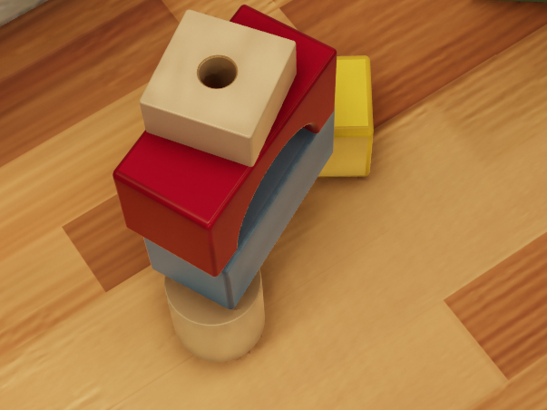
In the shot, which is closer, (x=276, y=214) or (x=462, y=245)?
(x=276, y=214)

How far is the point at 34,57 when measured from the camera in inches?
16.89

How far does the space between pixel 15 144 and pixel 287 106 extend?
0.434ft

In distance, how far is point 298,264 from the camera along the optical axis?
391mm

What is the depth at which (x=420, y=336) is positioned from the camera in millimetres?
379

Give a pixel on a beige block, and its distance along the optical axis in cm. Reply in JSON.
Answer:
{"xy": [203, 65], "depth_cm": 30.6}

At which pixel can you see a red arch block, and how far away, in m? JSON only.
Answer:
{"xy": [189, 199], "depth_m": 0.303}

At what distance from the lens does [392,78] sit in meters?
0.421

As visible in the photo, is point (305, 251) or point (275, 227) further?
point (305, 251)

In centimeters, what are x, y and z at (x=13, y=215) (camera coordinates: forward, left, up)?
(40.1, 8.3, -0.3)

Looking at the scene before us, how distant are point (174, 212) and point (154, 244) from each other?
0.037m

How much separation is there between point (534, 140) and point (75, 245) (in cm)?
15.1

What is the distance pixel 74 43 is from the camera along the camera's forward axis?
1.414 feet

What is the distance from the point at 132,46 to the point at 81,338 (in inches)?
4.20

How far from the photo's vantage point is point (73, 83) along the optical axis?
42.4 centimetres

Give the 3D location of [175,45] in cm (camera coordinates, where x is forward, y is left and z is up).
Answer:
(30.7, 2.4, 3.9)

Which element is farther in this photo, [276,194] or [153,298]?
[153,298]

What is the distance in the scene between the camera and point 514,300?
0.384 metres

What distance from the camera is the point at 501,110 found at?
0.415 m
